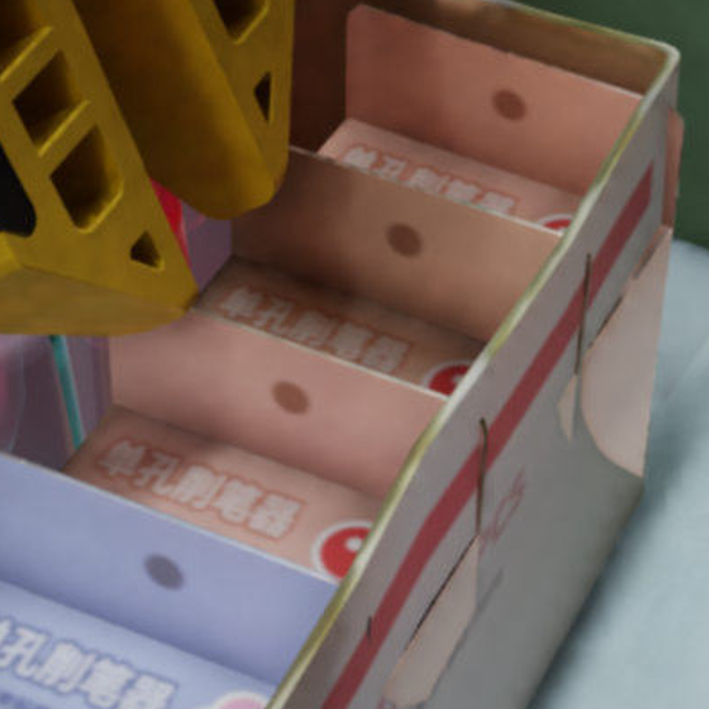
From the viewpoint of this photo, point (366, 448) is 34 centimeters away.
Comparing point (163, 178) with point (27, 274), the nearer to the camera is point (27, 274).
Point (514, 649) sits 38 centimeters from the camera.
